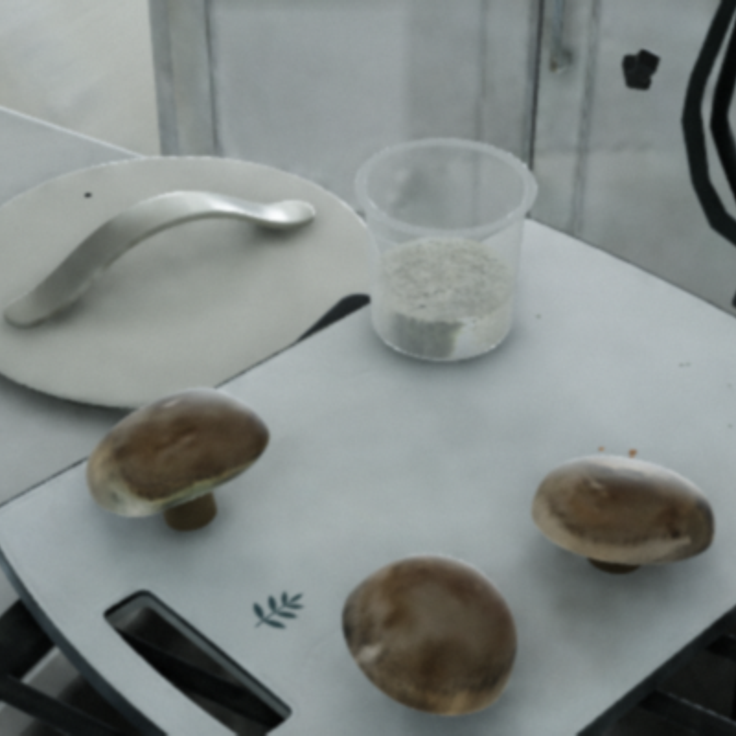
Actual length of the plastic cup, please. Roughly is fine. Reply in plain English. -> Looks like 0.09 m.
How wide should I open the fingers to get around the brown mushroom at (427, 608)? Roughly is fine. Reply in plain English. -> Probably around 0.05 m.
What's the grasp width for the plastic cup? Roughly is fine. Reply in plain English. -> I'd estimate 0.06 m.
